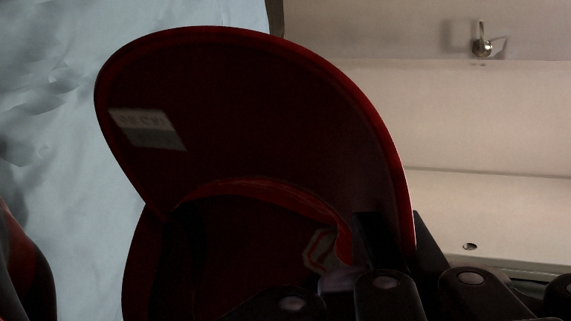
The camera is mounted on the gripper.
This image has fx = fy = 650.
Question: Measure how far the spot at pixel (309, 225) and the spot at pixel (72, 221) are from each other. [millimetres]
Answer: Approximately 165 millimeters

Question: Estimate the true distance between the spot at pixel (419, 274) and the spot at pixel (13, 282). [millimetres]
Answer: Approximately 206 millimeters

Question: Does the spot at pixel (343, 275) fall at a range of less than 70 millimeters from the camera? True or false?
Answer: False

